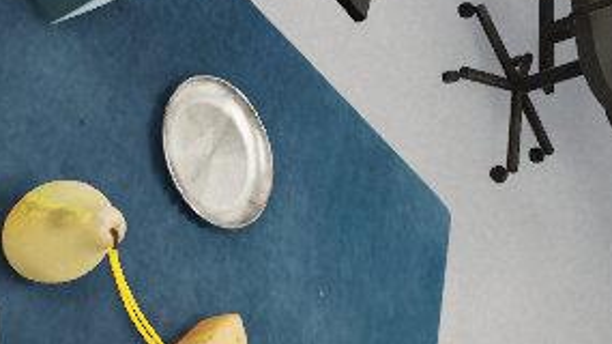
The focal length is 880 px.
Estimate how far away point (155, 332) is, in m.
0.674
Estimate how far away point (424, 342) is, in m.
0.960
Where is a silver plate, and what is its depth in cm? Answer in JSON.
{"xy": [230, 168], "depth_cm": 79.6}
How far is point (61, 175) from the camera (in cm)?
65.0
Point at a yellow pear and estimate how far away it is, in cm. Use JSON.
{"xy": [44, 244], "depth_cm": 56.1}
